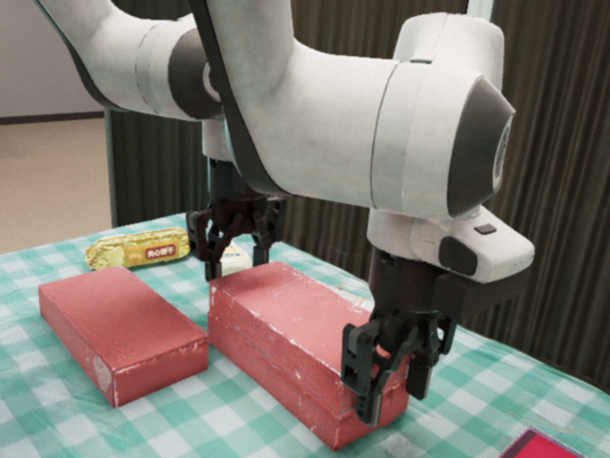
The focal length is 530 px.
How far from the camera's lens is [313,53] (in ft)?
1.10

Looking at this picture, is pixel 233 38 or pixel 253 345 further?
pixel 253 345

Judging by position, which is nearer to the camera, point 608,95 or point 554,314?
point 608,95

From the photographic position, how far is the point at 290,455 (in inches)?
20.03

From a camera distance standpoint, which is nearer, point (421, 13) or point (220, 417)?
point (220, 417)

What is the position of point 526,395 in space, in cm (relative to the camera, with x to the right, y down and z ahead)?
(26.0, 19.5, 62.1)

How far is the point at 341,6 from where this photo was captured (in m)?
1.12

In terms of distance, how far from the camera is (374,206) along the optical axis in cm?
33.8

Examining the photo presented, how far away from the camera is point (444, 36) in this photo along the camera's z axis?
13.70 inches

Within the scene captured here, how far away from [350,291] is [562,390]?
32.7 cm

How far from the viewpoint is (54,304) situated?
2.140ft

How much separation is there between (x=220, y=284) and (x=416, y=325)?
259mm

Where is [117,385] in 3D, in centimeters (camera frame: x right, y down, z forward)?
(-19.2, 16.0, 54.4)

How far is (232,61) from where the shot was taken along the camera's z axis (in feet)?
0.91

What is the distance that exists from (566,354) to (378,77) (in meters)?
0.64

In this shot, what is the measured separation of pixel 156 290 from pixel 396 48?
550 millimetres

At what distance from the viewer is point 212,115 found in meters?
0.54
